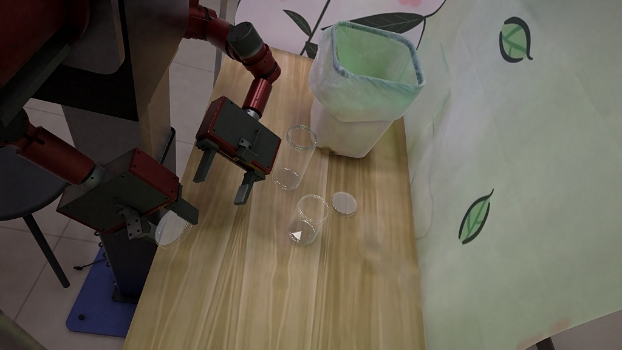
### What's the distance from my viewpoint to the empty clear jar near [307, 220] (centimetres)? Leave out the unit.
72.5

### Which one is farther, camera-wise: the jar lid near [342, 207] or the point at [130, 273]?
point at [130, 273]

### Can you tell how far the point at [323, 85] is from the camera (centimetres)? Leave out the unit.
80.2

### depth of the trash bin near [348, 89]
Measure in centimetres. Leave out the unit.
78.3

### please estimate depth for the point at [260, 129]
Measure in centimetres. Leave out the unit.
70.1

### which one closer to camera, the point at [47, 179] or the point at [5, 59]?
point at [5, 59]

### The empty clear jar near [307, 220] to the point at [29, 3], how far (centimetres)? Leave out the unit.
53.4

